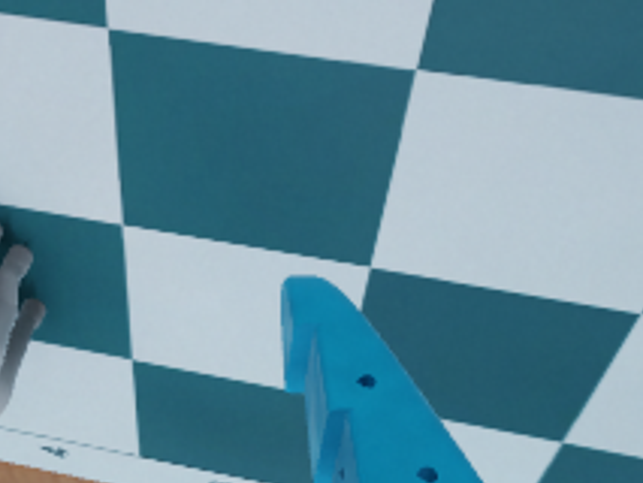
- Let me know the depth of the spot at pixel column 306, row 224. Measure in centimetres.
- 20.7cm
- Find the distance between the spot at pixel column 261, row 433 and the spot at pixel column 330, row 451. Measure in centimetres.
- 19.4cm
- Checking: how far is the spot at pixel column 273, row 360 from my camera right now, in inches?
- 9.8in
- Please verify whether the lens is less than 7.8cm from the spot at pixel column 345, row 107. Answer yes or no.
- No
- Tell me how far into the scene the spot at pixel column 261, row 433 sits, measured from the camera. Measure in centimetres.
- 27.9cm
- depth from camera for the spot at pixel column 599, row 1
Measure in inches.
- 6.2in
